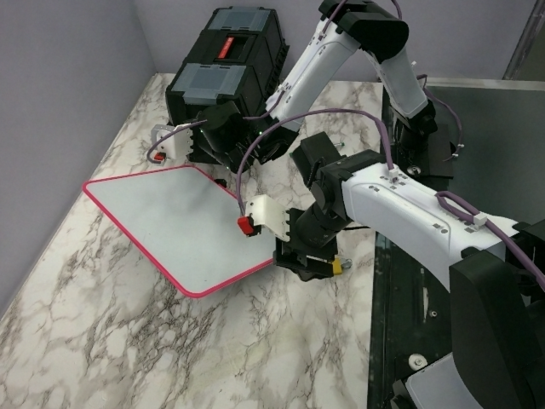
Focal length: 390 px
Input: I'd like to know which is nearer the camera: pixel (246, 388) or pixel (90, 56).
Output: For pixel (246, 388) versus pixel (90, 56), closer to the camera is pixel (246, 388).
Input: I'd like to know which is nearer the camera: pixel (413, 249) or pixel (104, 322).
Output: For pixel (413, 249) versus pixel (104, 322), closer to the camera is pixel (413, 249).
Input: I'd like to know which is nearer the camera: the whiteboard located at (203, 244) or pixel (460, 223).
Output: For the whiteboard located at (203, 244) versus pixel (460, 223), closer to the camera is pixel (460, 223).
Input: I'd like to know which is nearer the camera: pixel (102, 281) or pixel (249, 216).
Output: For pixel (102, 281) versus pixel (249, 216), closer to the camera is pixel (249, 216).
